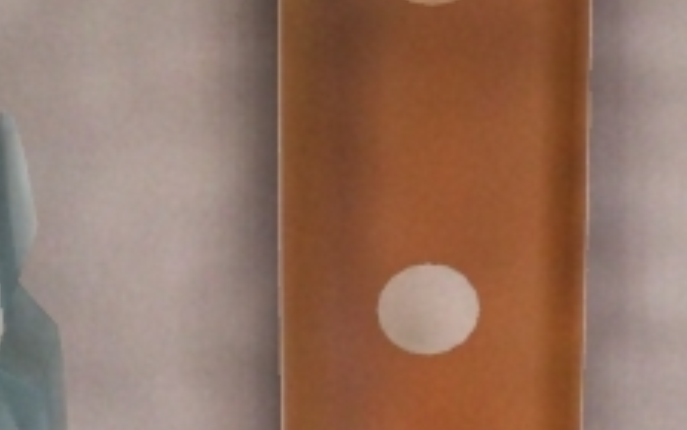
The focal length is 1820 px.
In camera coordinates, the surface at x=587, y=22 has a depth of 0.099 m.
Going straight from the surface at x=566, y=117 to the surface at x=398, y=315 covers 0.015 m.
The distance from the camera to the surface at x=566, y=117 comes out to 0.100 m.
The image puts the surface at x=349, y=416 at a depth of 0.107 m.
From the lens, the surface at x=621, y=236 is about 0.113 m away.
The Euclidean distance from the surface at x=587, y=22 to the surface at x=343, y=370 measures 0.025 m.
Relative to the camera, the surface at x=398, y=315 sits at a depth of 0.104 m.
